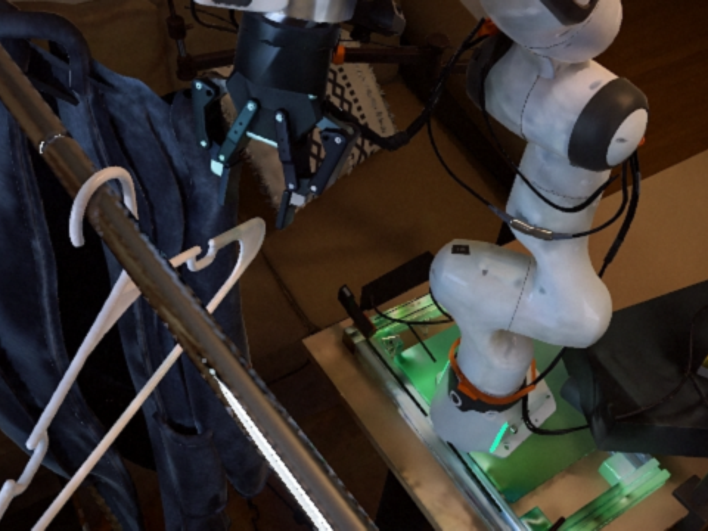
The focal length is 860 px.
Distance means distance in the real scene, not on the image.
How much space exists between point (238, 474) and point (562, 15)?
2.129 feet

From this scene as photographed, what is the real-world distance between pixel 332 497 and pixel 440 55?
1134 mm

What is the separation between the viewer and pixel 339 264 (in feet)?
6.785

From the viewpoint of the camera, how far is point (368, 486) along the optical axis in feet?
7.186

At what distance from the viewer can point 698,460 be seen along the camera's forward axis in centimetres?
148.9

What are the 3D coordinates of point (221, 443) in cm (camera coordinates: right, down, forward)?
(-15.3, 20.6, 99.6)

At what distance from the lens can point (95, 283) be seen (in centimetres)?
108.6

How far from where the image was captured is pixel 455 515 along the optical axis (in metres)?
1.381

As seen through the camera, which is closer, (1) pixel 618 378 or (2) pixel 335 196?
(1) pixel 618 378

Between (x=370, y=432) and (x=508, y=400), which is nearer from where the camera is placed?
(x=508, y=400)

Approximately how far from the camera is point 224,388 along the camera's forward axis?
41.5 cm

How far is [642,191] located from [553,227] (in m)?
0.961

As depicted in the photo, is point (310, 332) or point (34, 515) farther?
point (310, 332)

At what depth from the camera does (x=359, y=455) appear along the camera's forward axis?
2.246 m

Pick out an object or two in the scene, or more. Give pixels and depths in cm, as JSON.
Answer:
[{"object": "clothes rack", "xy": [152, 278], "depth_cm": 45.4}, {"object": "white hanger", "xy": [109, 316], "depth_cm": 56.4}]

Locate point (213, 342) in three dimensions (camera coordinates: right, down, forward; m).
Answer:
(-0.070, 0.039, 0.428)

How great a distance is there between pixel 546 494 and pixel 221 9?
4.346ft

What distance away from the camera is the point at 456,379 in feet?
4.377
